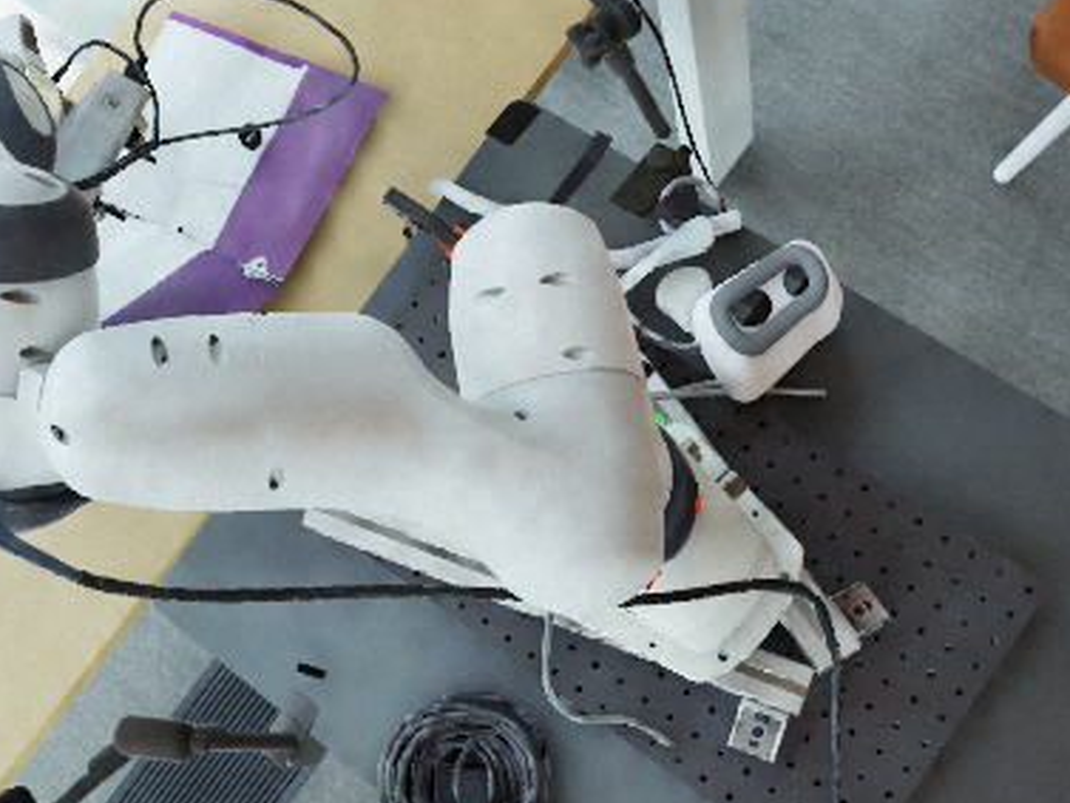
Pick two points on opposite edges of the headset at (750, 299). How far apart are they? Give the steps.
Actual size: about 13.7 cm
Endpoints: (691, 354), (811, 244)
Size in the image = sqrt((811 - 691)^2 + (354 - 244)^2) = 163 px
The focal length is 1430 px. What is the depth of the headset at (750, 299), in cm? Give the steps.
Depth = focal length * actual size / size in the image = 1430 * 13.7 / 163 = 120.2 cm
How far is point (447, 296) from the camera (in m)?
1.335
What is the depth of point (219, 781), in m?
2.168
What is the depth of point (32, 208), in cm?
75.7
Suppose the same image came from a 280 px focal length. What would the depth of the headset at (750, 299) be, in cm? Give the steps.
Depth = focal length * actual size / size in the image = 280 * 13.7 / 163 = 23.5 cm
